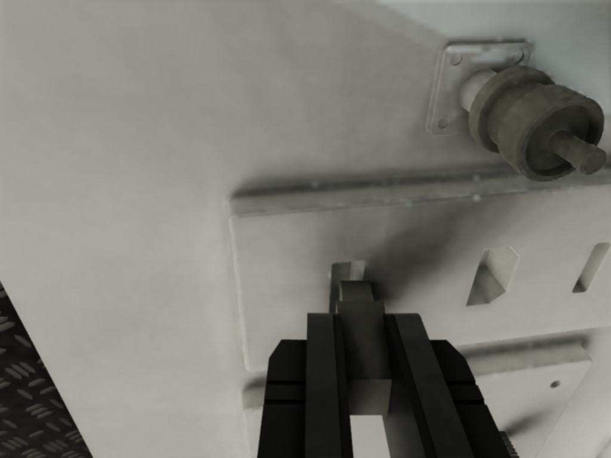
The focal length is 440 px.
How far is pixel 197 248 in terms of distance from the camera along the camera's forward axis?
0.323 feet

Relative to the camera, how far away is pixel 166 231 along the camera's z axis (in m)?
0.10

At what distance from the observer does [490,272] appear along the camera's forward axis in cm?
11.9

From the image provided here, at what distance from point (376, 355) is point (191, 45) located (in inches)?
2.56

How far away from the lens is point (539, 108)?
6.3 centimetres

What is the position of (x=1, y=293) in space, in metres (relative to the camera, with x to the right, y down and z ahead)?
(-0.073, 0.015, 0.105)

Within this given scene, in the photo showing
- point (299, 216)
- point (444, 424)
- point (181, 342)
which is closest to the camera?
point (444, 424)

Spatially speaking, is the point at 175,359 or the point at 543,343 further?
the point at 543,343

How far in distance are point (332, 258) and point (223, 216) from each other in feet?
0.08

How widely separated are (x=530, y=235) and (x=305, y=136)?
58 mm

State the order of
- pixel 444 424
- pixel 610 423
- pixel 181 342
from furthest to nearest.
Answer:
pixel 610 423 > pixel 181 342 > pixel 444 424

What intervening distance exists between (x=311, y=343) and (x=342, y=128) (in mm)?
42

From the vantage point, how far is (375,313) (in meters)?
0.09

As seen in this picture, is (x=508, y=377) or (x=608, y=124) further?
(x=508, y=377)

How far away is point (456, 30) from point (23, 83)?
0.08 m

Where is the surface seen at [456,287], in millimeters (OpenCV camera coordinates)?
(37, 14, 108)

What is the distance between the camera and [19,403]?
129mm

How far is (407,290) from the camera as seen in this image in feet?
0.35

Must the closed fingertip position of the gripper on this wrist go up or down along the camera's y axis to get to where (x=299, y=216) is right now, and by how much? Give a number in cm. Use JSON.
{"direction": "up", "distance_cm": 3.1}

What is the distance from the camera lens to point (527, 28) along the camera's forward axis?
0.08 metres

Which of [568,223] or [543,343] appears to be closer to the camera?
[568,223]

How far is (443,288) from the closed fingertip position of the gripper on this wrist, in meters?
0.03

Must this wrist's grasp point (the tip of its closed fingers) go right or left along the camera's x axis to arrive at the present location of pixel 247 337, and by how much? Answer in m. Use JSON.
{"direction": "left", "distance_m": 0.025}

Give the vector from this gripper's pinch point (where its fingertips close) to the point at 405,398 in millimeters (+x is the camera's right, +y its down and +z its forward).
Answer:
(5, -1, -17)

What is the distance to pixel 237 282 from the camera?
96 mm

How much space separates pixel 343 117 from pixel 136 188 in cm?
4.3

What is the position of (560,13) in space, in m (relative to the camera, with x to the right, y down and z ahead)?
(0.047, -0.040, 0.081)
